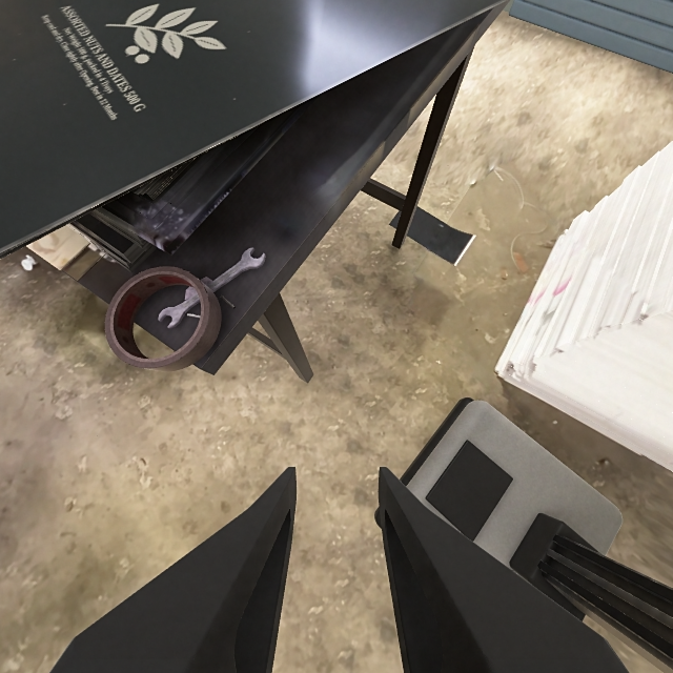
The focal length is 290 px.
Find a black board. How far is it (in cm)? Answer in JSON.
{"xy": [424, 225], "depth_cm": 125.5}
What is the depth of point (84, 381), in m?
1.049
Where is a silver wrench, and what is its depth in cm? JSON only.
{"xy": [253, 263], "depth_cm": 29.4}
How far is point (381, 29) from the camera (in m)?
0.251
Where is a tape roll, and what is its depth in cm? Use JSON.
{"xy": [117, 339], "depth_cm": 25.1}
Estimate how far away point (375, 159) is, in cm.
35.7
